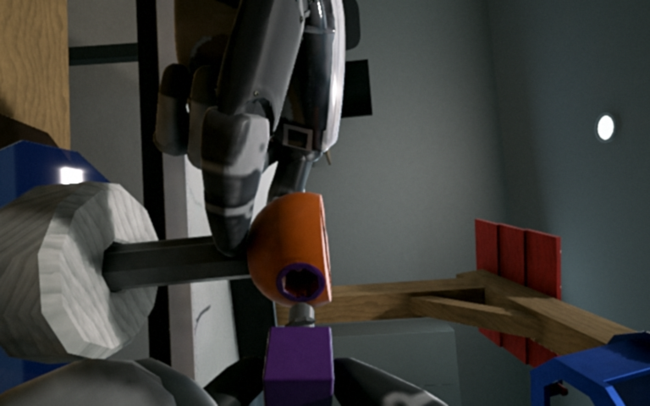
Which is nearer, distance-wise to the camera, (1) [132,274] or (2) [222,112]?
(2) [222,112]

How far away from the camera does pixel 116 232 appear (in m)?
0.15

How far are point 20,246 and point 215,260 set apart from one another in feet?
0.21

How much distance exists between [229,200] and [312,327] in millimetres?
49

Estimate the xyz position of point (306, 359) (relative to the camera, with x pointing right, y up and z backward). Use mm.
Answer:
(-5, -39, -90)

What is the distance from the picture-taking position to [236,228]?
0.422ft

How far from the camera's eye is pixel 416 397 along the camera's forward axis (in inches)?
3.30

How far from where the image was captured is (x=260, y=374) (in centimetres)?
9.4

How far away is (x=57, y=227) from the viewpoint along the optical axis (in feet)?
0.41

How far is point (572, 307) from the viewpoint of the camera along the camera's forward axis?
0.28 meters

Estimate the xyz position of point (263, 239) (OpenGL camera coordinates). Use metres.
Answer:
(-0.022, -0.013, -0.133)

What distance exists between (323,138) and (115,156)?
1.47m

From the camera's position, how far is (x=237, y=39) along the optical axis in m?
0.12

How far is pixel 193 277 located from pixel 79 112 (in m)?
1.37

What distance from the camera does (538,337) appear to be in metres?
0.28

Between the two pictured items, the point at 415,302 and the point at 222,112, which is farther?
the point at 415,302

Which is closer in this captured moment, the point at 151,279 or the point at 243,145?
the point at 243,145
